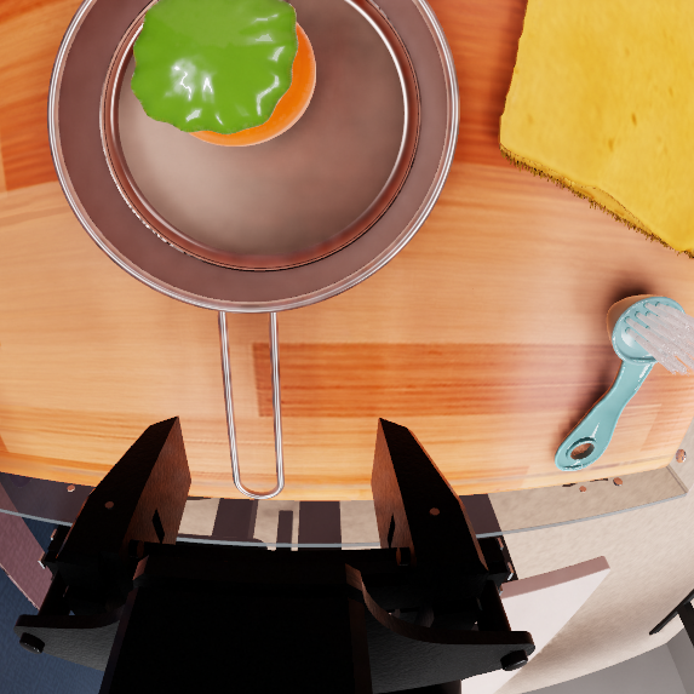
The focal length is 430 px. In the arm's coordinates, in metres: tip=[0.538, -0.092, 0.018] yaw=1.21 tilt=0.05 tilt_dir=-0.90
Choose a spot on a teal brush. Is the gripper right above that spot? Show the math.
Teal brush: pixel (663, 321)
Going straight down, the gripper lands at: (281, 428)
Gap right in the picture ≈ 0.134 m
Gap up in the picture ≈ 0.038 m
Picture right, in the arm's axes = (cos(yaw), sin(yaw)) = (cos(1.21), sin(1.21)) = (0.353, 0.936)
Picture up, in the arm's axes = (-sin(yaw), cos(yaw)) = (-0.936, 0.353)
Move = gap right · picture right + gap up · picture up = 0.134 · (0.353, 0.936) + 0.038 · (-0.936, 0.353) = (0.012, 0.139) m
Target = tip + move = (0.538, -0.092) + (0.012, 0.139) = (0.550, 0.047) m
Distance to move = √(0.012² + 0.139²) = 0.140 m
Lined up (within 0.02 m)? 0.140 ≥ 0.02, so no
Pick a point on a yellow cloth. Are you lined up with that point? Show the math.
Yellow cloth: pixel (624, 90)
Going straight down, the gripper lands at: (281, 428)
Gap right in the picture ≈ 0.108 m
Gap up in the picture ≈ 0.112 m
Picture right, in the arm's axes = (cos(yaw), sin(yaw)) = (cos(1.21), sin(1.21)) = (0.353, 0.936)
Picture up, in the arm's axes = (-sin(yaw), cos(yaw)) = (-0.936, 0.353)
Move = gap right · picture right + gap up · picture up = 0.108 · (0.353, 0.936) + 0.112 · (-0.936, 0.353) = (-0.067, 0.141) m
Target = tip + move = (0.538, -0.092) + (-0.067, 0.141) = (0.471, 0.049) m
Distance to move = √((-0.067)² + 0.141²) = 0.156 m
Lined up (within 0.02 m)? 0.156 ≥ 0.02, so no
